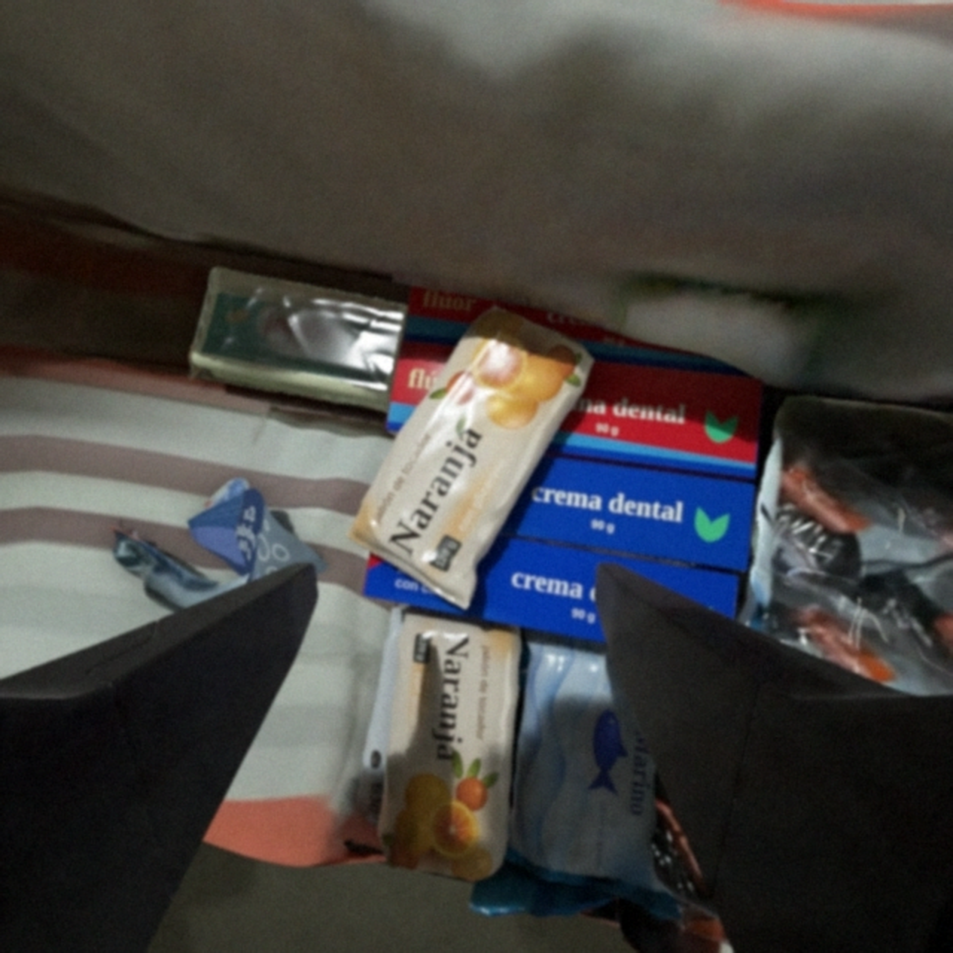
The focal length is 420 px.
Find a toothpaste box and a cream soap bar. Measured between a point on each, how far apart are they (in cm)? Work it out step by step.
Toothpaste box: pixel (694, 511), depth ~ 16.8 cm
Cream soap bar: pixel (451, 824), depth ~ 17.6 cm
Difference across the image ~ 16.5 cm
Depth difference = 17.6 - 16.8 = 0.8 cm
Straight-line distance = sqrt(difference across the image**2 + depth difference**2) = sqrt(16.5**2 + 0.8**2) = 16.5 cm
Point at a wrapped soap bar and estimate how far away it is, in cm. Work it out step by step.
Location: (359, 332)
Edge pixels: (286, 392), (307, 284)
Span in the image = sqrt((307 - 286)**2 + (392 - 284)**2) = 110 px
Physical span ~ 6.1 cm
Depth = focal length * physical span / span in the image = 420 * 6.1 / 110 = 23.3 cm
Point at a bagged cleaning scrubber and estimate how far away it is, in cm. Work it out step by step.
Location: (843, 535)
Edge pixels: (794, 568), (850, 466)
Span in the image = sqrt((850 - 794)**2 + (568 - 466)**2) = 116 px
Physical span ~ 4.8 cm
Depth = focal length * physical span / span in the image = 420 * 4.8 / 116 = 17.4 cm
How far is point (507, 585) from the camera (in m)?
0.173
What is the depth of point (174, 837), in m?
0.060
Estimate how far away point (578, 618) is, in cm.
16.8
